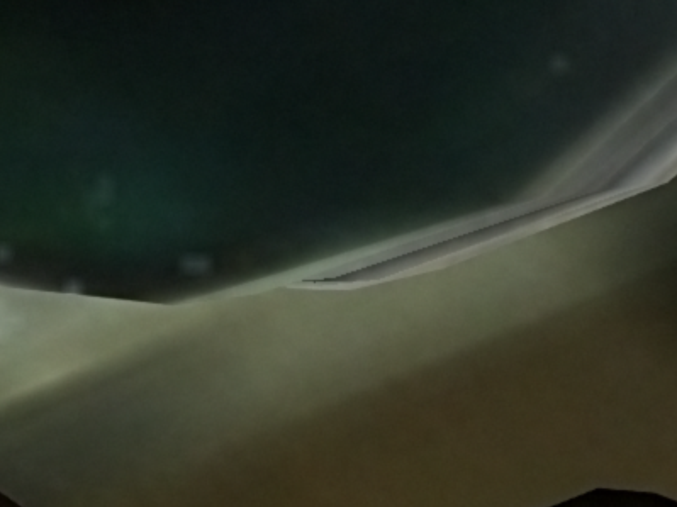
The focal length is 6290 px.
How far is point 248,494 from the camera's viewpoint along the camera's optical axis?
4.108 ft

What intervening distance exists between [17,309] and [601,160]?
1.883 ft

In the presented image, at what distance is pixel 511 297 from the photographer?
120.4cm

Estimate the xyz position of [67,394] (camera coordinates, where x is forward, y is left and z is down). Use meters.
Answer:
(1.195, 0.052, 0.027)

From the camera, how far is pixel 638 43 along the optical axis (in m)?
0.563

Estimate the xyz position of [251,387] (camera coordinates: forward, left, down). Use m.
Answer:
(1.211, 0.017, 0.026)

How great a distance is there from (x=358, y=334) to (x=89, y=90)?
66.7cm

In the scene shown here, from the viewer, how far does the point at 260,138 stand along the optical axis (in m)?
0.546

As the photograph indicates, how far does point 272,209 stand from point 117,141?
0.018 m

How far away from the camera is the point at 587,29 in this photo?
1.824ft

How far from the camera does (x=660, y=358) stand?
1243 mm

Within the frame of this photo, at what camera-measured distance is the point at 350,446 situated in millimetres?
1244

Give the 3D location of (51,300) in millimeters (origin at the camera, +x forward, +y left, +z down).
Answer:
(1161, 53, 9)

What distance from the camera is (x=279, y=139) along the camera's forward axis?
547 millimetres

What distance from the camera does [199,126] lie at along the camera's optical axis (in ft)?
1.784
